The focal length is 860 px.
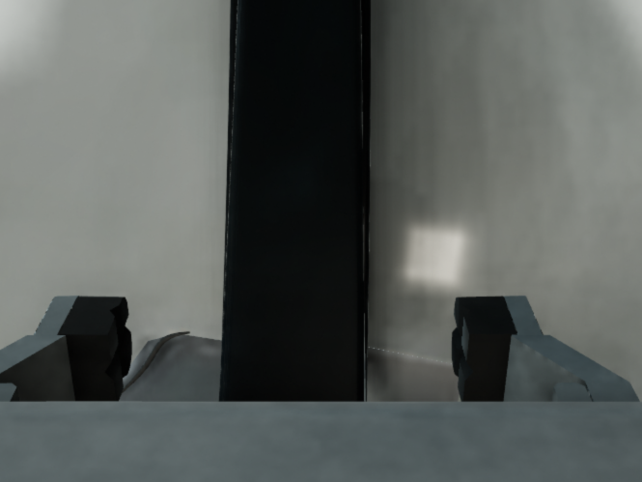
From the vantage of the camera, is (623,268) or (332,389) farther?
(623,268)

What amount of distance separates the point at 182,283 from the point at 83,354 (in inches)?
2.42

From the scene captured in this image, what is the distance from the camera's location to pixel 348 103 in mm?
174

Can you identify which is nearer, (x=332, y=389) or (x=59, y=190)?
(x=332, y=389)

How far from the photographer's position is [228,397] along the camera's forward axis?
0.578ft

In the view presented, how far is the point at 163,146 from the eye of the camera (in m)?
0.220

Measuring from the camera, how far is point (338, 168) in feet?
0.572

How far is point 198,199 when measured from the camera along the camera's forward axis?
0.223 meters

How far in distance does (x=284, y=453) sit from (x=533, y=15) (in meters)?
0.140

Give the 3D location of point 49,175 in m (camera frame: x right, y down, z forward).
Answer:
(-0.070, -0.017, 0.221)

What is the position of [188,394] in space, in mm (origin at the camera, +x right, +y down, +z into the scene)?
(-36, 42, 235)

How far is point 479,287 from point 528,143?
4.0 centimetres

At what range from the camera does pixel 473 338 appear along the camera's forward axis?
168 millimetres

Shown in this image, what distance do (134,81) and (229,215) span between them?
2.42 inches

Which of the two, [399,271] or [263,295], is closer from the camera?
[263,295]

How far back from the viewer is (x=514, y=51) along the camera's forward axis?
0.217 metres

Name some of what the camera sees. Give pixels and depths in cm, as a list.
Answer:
- black stapler [285, 312]: 17.5 cm

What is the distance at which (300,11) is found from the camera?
0.568 ft
